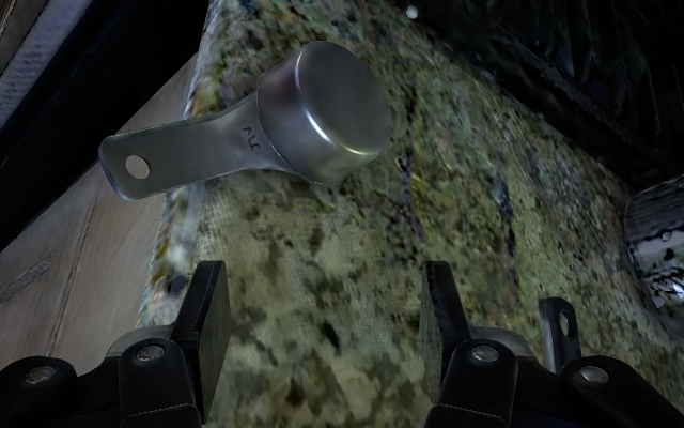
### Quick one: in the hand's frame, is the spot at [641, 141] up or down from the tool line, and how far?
6.5 centimetres down.

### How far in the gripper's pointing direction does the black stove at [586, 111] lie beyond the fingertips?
29.4 centimetres.

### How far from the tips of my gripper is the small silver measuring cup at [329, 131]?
9.8 centimetres.

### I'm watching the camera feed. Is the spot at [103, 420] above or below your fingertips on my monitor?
Below.

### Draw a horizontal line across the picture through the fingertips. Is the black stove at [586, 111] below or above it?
Above.

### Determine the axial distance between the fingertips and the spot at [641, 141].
33.9 centimetres.

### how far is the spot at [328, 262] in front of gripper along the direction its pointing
9.1 centimetres.

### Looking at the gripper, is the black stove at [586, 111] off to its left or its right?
Right.

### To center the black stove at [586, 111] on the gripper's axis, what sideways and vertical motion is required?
17.2 centimetres to the right, then 3.0 centimetres down.

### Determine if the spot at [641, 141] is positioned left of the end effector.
No.

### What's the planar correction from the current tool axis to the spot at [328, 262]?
0.1 centimetres to the left, then 4.0 centimetres down.

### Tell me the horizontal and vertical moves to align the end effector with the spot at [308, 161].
0.9 centimetres to the left, then 0.0 centimetres up.

